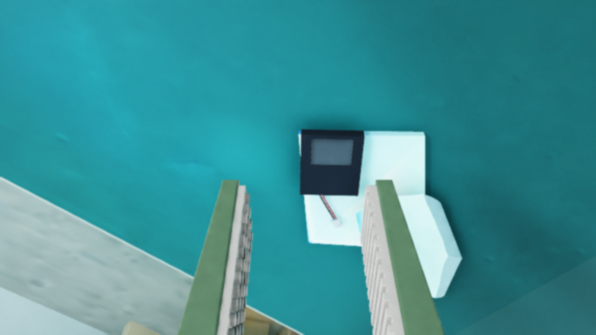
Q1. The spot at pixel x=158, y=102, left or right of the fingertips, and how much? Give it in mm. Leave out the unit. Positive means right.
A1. -57

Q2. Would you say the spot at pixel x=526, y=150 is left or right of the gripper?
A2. right

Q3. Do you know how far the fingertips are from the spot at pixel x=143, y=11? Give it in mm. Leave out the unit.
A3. 92

